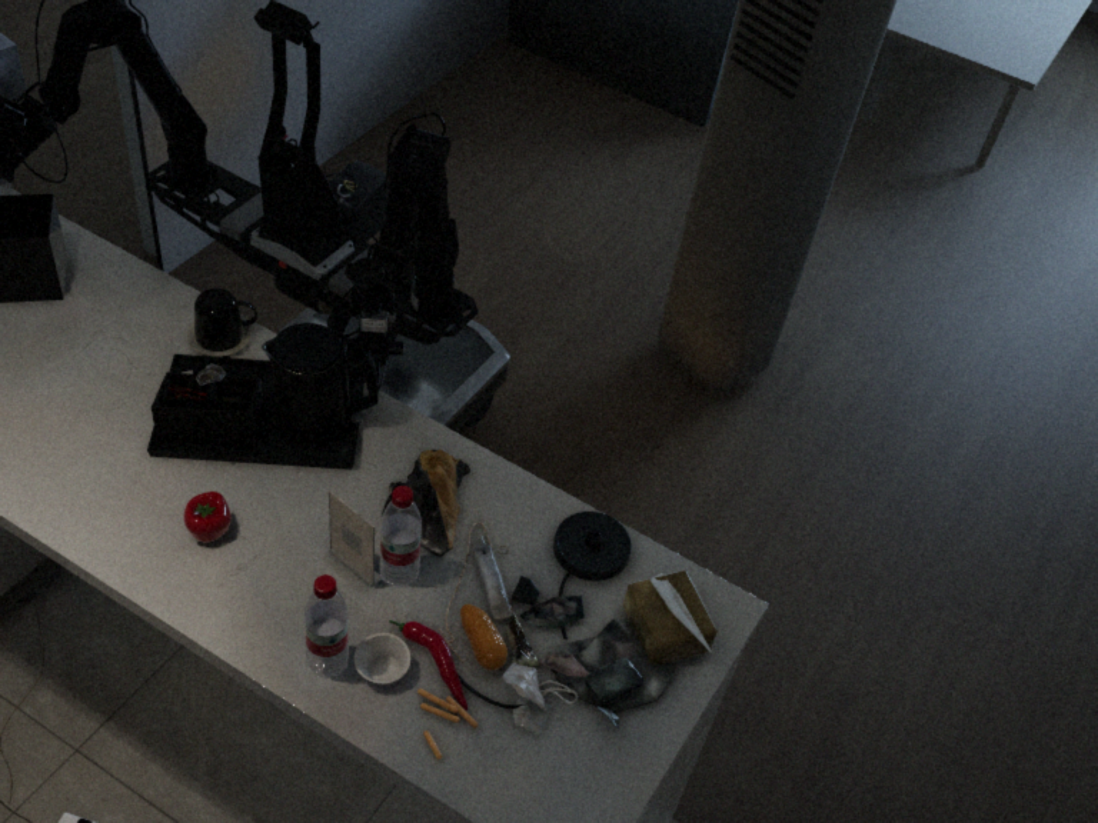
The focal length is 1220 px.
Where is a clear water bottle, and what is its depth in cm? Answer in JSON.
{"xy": [322, 630], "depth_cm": 174.2}
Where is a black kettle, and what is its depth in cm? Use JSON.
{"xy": [312, 412], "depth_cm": 207.9}
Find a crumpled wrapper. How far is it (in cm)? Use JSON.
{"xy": [571, 610], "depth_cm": 195.7}
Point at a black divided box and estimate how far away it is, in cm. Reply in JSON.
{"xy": [193, 417], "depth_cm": 206.3}
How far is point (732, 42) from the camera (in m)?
2.889
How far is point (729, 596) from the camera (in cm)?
202.8
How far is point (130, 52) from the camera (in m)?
2.366
